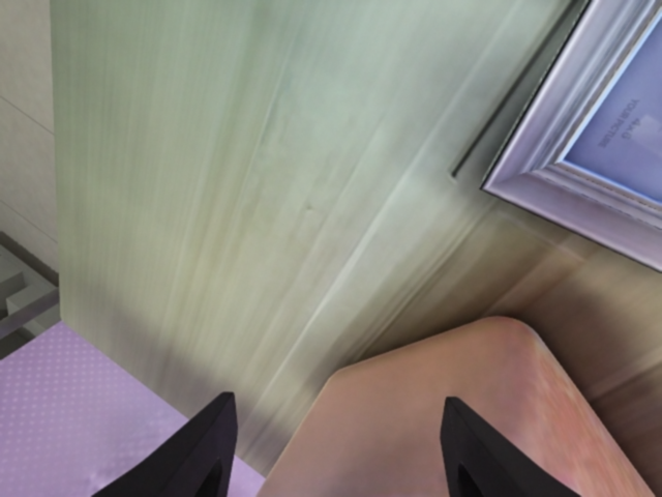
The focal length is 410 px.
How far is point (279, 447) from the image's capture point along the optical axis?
45.1 centimetres

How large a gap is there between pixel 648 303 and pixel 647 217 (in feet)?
0.195

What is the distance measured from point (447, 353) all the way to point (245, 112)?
0.196m

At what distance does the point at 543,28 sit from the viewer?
0.178m

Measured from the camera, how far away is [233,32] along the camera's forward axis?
239mm

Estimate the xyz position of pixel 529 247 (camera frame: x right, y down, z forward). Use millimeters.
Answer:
(110, 0, 227)

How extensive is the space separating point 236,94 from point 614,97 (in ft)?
0.664

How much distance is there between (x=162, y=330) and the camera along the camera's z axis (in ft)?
1.431

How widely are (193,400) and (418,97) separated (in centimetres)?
42.7

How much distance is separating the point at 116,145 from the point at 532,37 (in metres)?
0.301

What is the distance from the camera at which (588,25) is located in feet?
0.511

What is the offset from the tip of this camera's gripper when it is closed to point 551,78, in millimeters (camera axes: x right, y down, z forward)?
(89, -112, 63)

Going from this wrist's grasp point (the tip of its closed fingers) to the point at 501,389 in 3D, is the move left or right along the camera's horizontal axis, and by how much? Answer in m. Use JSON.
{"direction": "right", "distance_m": 0.080}

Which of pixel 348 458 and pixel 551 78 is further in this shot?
pixel 348 458

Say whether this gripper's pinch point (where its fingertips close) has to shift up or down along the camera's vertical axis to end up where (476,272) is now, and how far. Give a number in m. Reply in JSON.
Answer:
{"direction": "up", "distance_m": 0.027}

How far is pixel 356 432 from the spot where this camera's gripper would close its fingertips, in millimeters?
146

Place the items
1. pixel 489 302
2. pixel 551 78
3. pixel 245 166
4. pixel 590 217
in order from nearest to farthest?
pixel 551 78
pixel 590 217
pixel 489 302
pixel 245 166

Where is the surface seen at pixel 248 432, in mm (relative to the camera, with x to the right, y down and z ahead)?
(-94, 209, 464)

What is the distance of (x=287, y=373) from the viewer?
0.378 meters

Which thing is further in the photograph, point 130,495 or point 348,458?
point 348,458

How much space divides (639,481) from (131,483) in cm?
30.9

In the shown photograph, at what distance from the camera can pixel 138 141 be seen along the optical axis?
1.035ft

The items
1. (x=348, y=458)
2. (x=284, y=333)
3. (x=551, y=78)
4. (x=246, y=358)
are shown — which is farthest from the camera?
(x=246, y=358)

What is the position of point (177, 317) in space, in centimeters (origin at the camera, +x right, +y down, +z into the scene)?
(-15.5, 6.9, 41.2)

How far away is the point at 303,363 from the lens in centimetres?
36.1

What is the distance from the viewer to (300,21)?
0.722ft

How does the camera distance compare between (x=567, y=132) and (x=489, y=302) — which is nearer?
(x=567, y=132)
